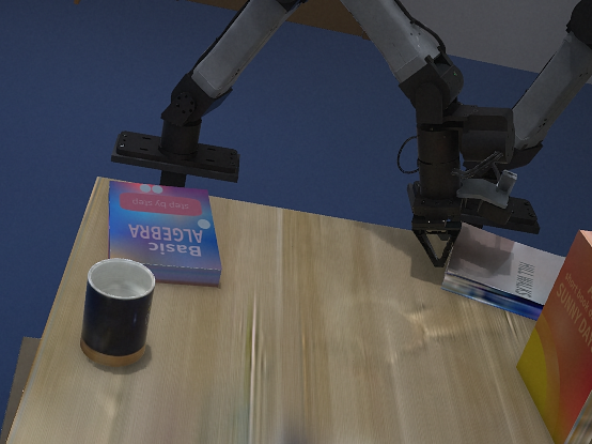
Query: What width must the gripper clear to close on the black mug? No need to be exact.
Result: 8 centimetres
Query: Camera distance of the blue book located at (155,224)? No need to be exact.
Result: 130 centimetres
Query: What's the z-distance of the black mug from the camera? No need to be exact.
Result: 105 centimetres
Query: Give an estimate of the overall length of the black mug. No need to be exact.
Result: 13 centimetres
